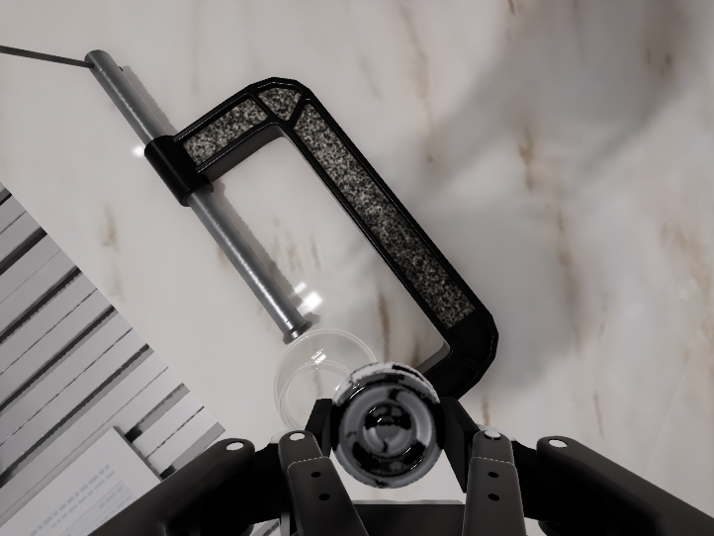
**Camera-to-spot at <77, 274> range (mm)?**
303

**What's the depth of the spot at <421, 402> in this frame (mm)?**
144

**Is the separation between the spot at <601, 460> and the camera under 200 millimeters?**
yes

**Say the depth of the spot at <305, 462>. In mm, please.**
89

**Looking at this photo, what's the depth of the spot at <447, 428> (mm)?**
141

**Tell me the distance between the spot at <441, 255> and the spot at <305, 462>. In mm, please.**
189

